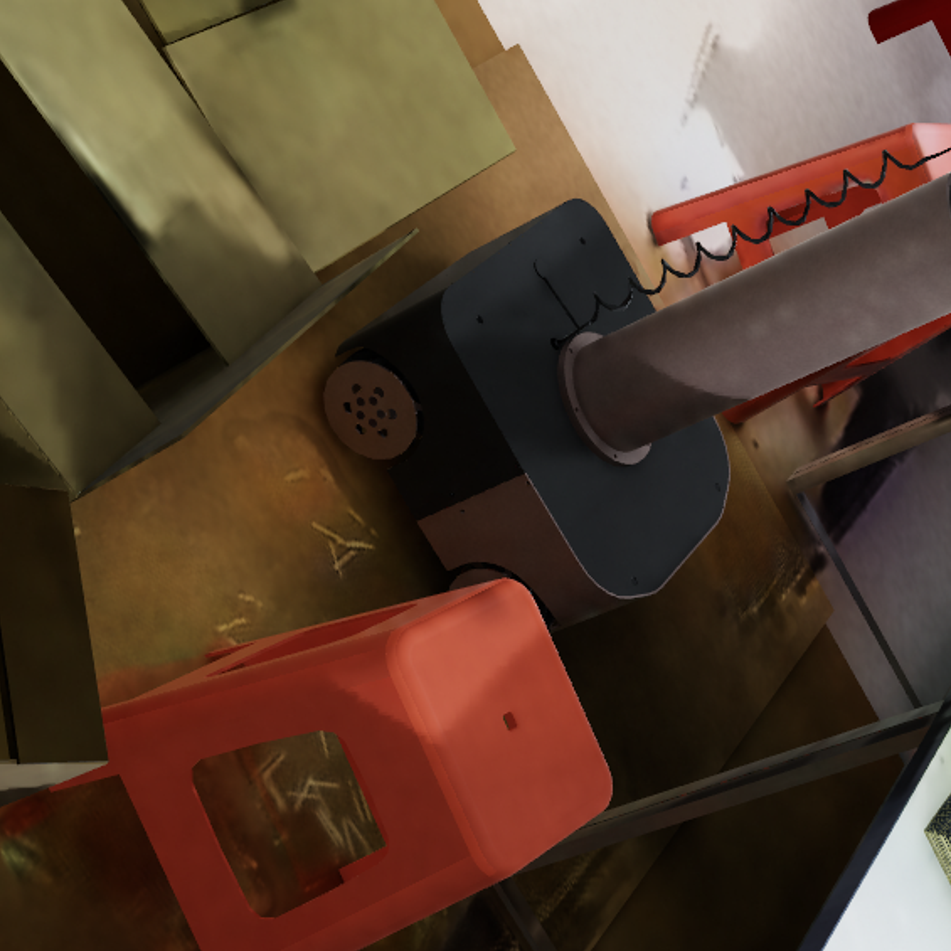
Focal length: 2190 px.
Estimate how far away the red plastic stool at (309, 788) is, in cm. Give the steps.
Physical size ≈ 47.3 cm
Edges: (160, 861), (563, 665)
Size in pixels = √((563 - 160)² + (861 - 665)²) = 448 px
Distance = focal length · physical size / size in pixels = 2190 · 47.3 / 448 = 231.2 cm
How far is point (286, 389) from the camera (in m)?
2.860
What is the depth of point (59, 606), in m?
1.928
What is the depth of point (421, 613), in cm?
223.6
